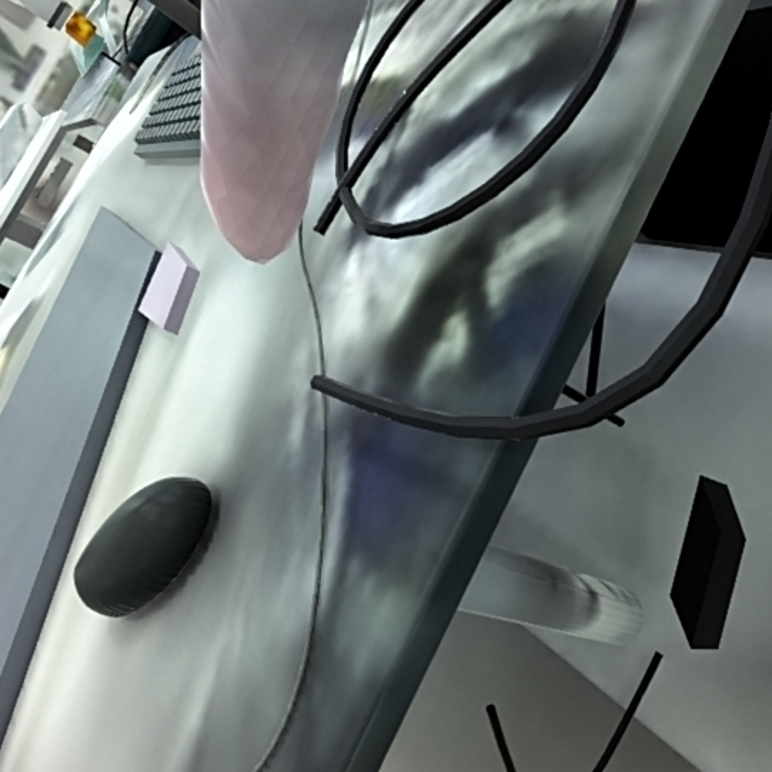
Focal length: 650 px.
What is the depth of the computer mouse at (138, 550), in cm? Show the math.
True size ~ 8.9 cm
Edges: (85, 604), (205, 484)
Size in the image = sqrt((205 - 85)**2 + (604 - 484)**2) = 170 px
Distance from the camera = focal length * true size / size in the image = 650 * 8.9 / 170 = 34.0 cm
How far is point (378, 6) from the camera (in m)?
0.476
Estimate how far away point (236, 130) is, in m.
0.229
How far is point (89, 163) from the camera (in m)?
1.133
